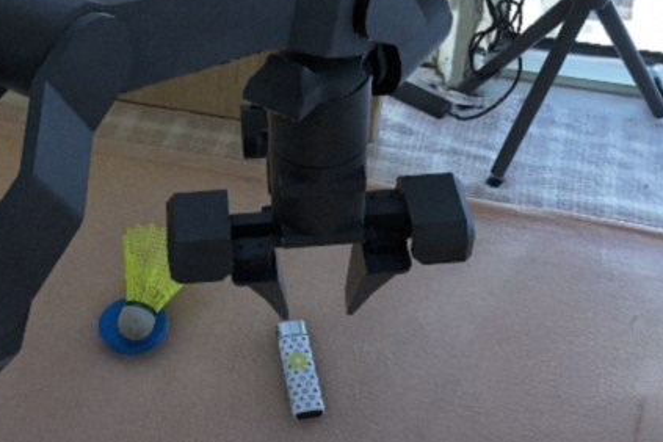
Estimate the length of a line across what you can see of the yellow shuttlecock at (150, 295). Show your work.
Real size ~ 8.3 cm
Endpoints: (148, 335), (154, 226)
Size in the image = sqrt((154 - 148)**2 + (335 - 226)**2) = 109 px
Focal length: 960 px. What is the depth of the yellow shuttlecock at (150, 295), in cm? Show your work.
Distance from the camera = focal length * real size / size in the image = 960 * 8.3 / 109 = 73.1 cm
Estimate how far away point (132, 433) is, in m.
0.688
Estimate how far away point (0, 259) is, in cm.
30.0
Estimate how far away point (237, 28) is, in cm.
39.8
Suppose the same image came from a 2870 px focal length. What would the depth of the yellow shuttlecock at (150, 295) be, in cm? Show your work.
Distance from the camera = focal length * real size / size in the image = 2870 * 8.3 / 109 = 218.5 cm
